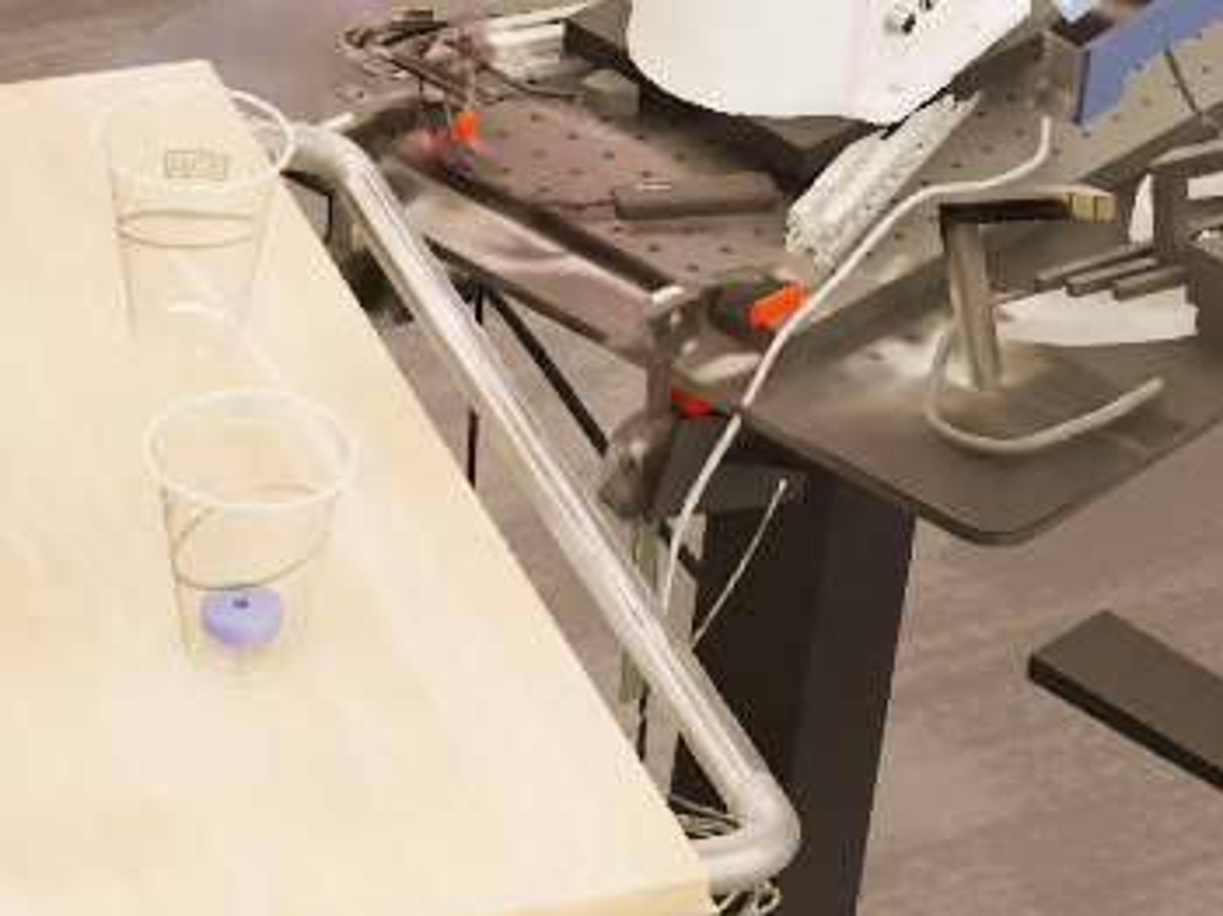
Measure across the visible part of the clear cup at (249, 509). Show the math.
Real span ≈ 13.0 cm
Edge pixels: (249, 388), (249, 681)
Span in the image = 681 − 388 = 293 px
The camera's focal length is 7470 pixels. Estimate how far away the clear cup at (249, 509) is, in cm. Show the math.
Distance from the camera = focal length × real span ÷ span in the image = 7470 × 13.0 ÷ 293 = 331.4 cm
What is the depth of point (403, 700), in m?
3.317
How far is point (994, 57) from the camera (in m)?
3.882
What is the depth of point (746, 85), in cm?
380.4
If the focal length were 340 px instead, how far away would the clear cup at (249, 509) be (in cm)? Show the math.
Distance from the camera = focal length × real span ÷ span in the image = 340 × 13.0 ÷ 293 = 15.1 cm
